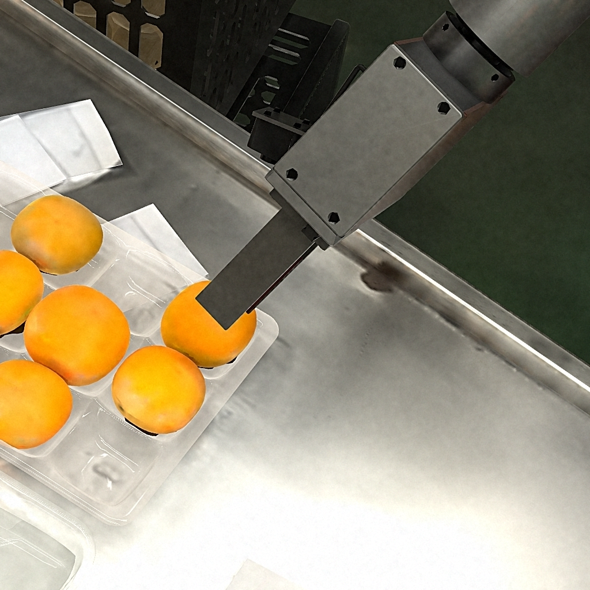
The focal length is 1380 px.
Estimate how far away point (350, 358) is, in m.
0.815
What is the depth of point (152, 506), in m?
0.736
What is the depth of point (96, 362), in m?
0.740
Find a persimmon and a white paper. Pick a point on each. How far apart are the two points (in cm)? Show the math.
Persimmon: at (83, 341), depth ≈ 73.5 cm
White paper: at (87, 148), depth ≈ 88.5 cm
Gap across the image ≈ 12.0 cm
Depth gap = 88.5 - 73.5 = 15.0 cm
Distance = √(gap across the image² + depth gap²) = √(12.0² + 15.0²) = 19.2 cm
